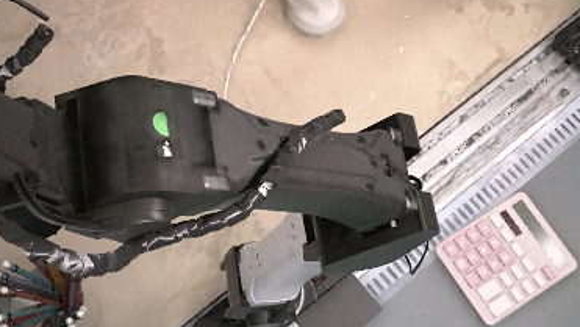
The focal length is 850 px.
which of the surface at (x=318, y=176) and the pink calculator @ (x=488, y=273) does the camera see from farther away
Farther: the pink calculator @ (x=488, y=273)
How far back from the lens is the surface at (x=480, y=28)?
116.7 cm or so.
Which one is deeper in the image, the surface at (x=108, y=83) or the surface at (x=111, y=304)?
My answer is the surface at (x=111, y=304).
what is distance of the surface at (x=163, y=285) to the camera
The depth is 104.9 cm.
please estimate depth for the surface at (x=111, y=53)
Maybe 114.2 cm.
